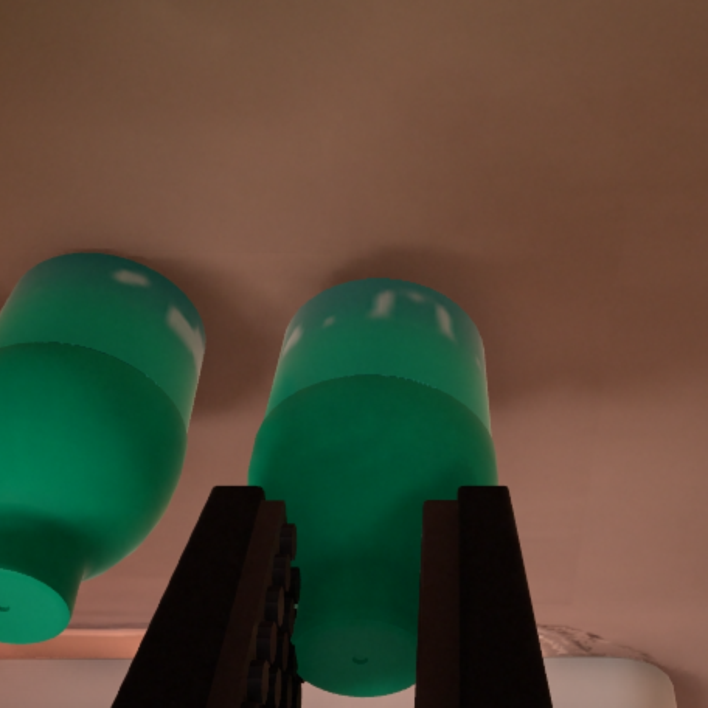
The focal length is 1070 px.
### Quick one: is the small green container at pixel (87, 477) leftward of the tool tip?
Yes

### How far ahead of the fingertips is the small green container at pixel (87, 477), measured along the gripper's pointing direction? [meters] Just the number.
0.011

